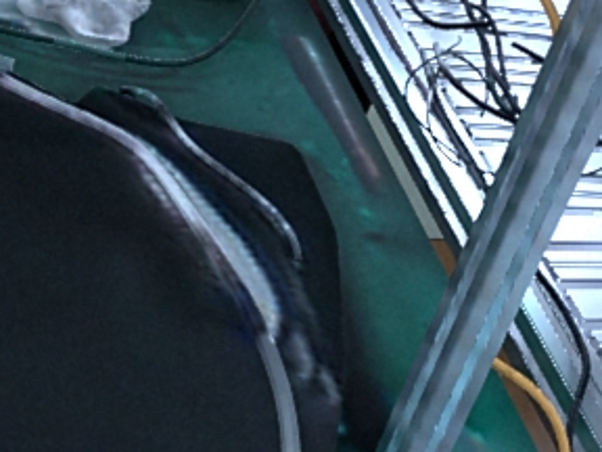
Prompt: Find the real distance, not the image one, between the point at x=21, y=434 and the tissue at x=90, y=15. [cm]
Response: Just about 42.4 centimeters.

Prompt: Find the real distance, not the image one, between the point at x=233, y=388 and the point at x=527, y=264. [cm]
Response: Just about 21.2 centimeters.

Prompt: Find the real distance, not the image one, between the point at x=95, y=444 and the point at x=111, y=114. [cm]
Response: Just about 30.7 centimeters.

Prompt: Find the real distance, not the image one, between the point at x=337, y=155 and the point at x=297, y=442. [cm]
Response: Just about 31.6 centimeters.

